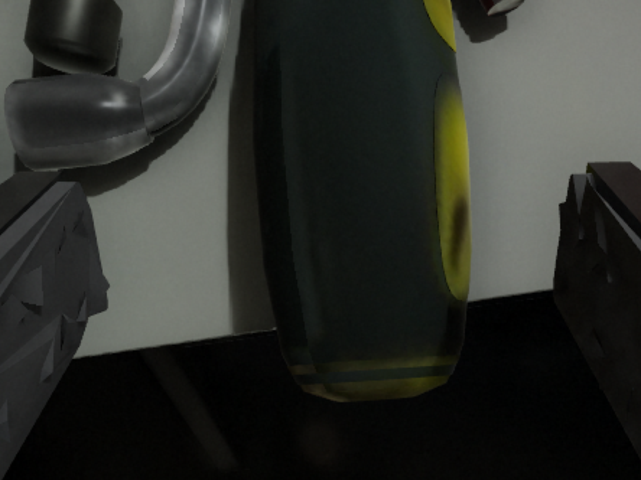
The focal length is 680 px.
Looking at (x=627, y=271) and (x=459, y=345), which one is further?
(x=459, y=345)

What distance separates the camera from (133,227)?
12.6 cm

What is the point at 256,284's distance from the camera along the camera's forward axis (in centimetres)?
12.3

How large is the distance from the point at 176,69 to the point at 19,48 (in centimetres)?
3.4

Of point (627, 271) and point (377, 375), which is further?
point (377, 375)

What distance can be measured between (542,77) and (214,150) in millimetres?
61

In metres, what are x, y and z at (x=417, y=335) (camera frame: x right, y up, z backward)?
(0.013, -0.013, -0.089)

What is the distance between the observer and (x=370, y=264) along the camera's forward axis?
0.088 m

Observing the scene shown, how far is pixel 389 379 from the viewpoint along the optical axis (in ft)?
0.292

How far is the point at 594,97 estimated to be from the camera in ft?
0.407

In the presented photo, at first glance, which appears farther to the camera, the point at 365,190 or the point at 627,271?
the point at 365,190

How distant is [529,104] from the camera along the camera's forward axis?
12.5 cm

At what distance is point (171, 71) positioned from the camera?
11.9 cm

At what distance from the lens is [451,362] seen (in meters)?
0.094

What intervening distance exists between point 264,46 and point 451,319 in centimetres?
4.7

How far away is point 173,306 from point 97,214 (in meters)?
0.022

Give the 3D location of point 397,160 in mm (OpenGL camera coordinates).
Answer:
(10, 10, -90)
